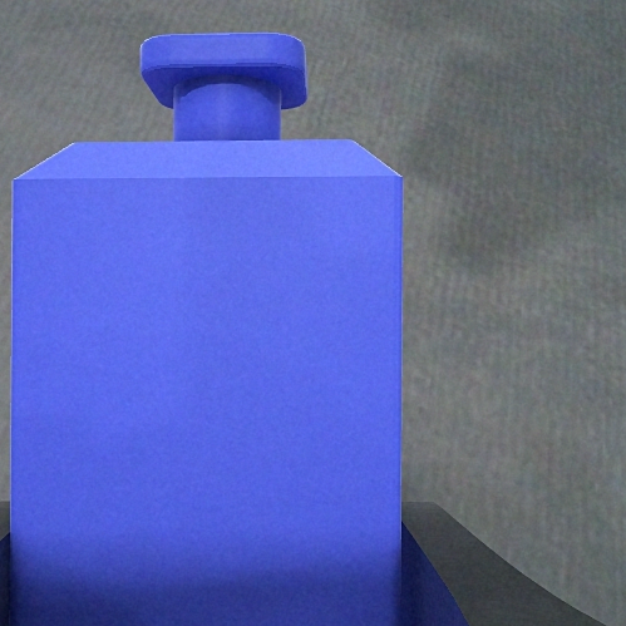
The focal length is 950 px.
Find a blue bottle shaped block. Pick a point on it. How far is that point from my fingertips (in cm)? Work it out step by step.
Where the fingertips would meet: pixel (218, 567), depth: about 13.0 cm
Blue bottle shaped block: pixel (274, 512), depth: about 10.8 cm
Forward = object depth - fingertip depth = 10.8 - 13.0 = -2.2 cm
Right of the fingertips: about 0.7 cm
Down from the fingertips: about -1.1 cm
Straight-line distance = sqrt(forward^2 + right^2 + down^2) = sqrt((-2.2)^2 + 0.7^2 + (-1.1)^2) = 2.6 cm
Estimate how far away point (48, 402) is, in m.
0.11
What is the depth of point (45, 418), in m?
0.11
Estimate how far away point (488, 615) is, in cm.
8.8
